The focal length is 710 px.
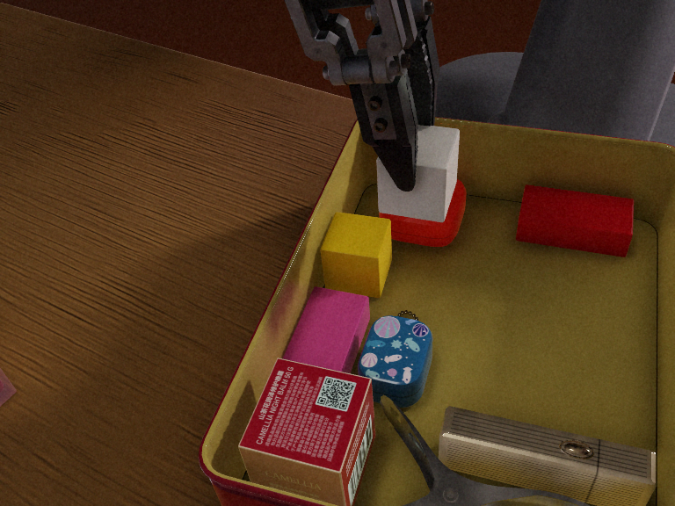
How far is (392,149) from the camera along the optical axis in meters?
0.292

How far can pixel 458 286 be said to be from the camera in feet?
1.259

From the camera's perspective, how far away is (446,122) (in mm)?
401

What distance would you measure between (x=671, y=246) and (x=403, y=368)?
0.497 ft

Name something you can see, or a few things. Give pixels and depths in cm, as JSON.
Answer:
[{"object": "yellow cube", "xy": [350, 245], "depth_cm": 36.7}, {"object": "red block", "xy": [596, 234], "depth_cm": 38.2}, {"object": "small blue keychain box", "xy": [391, 373], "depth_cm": 32.3}]

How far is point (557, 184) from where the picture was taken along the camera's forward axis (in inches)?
16.11

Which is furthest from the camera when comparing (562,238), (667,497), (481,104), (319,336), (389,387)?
(481,104)

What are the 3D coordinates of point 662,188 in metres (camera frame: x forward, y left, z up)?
(0.386, -0.177, 0.035)

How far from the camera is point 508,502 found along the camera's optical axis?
11.55 inches

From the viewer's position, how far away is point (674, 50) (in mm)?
788

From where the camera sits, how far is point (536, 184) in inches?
16.28

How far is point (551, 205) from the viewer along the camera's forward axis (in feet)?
1.301

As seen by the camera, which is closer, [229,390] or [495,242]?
[229,390]

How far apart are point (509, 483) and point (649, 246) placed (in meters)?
0.170

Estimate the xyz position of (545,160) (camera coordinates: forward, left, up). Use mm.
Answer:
(400, -118, 52)

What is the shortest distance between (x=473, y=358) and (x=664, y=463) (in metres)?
0.096

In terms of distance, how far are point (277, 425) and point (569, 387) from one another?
0.145m

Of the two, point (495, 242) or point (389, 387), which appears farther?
point (495, 242)
